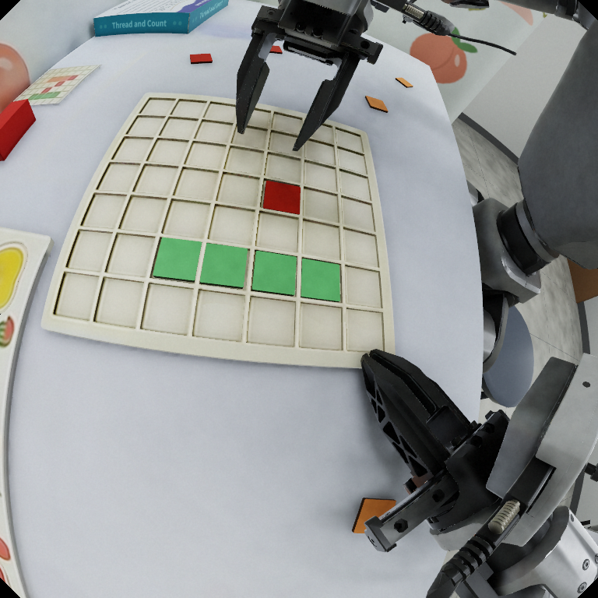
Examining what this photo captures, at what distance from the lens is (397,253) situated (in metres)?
0.202

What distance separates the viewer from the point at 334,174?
20.6 centimetres

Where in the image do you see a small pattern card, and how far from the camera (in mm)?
(58, 93), 161 mm

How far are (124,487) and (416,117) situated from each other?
1.509 ft

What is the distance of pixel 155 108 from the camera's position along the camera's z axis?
18.2 cm

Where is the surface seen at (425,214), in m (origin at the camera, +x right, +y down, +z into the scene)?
(0.114, -0.076, 0.228)

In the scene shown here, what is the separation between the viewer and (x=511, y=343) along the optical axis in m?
0.627

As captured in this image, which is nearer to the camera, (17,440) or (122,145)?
(17,440)

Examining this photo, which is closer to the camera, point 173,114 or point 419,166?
point 173,114

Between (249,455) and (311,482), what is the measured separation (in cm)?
3.9

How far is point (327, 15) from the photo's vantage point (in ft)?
0.327

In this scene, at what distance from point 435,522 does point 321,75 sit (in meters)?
0.416

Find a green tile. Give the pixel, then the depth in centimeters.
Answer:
(270, 265), 16.2 centimeters

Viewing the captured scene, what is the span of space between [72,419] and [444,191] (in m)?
0.357

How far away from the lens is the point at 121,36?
21.8 cm

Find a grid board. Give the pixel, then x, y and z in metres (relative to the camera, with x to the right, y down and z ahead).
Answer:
[178,177], at (-0.081, -0.081, 0.165)

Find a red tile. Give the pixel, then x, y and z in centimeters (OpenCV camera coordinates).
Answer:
(291, 201), at (-0.5, -6.6, 18.1)

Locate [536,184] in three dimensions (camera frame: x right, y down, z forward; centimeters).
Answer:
(24.4, -11.7, 20.0)

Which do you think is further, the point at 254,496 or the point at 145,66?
the point at 145,66

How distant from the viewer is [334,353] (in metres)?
0.157

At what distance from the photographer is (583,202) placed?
0.449 feet
